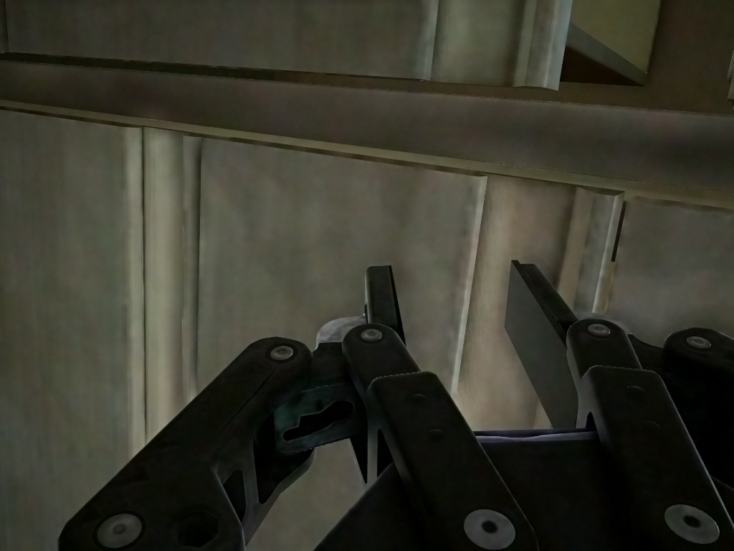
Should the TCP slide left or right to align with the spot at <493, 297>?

right

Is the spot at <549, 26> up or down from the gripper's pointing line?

up

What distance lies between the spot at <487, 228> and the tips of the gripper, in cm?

~3.4 cm

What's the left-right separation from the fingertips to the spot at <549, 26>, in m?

right by 0.028 m

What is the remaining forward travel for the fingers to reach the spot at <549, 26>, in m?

~0.026 m

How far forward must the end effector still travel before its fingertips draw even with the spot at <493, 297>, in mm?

~22 mm

